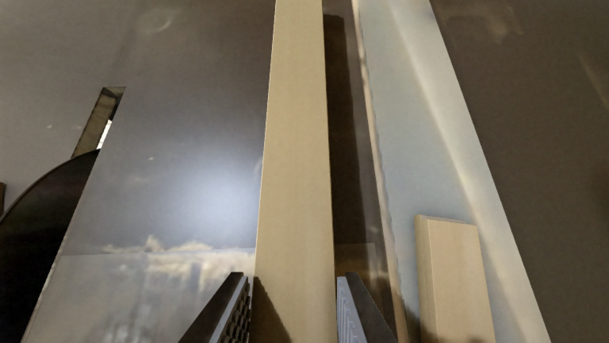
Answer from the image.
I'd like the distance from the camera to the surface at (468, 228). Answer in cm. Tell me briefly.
Estimated at 13 cm.
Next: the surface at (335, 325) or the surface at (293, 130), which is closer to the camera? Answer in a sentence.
It's the surface at (335, 325).
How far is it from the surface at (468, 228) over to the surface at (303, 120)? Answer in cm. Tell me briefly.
Roughly 13 cm.
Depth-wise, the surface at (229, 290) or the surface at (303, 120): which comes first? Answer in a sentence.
The surface at (229, 290) is in front.
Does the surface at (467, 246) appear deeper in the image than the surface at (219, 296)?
yep
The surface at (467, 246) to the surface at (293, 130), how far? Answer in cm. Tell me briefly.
14 cm
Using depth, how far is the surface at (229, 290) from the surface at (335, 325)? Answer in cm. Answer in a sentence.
It's about 4 cm.
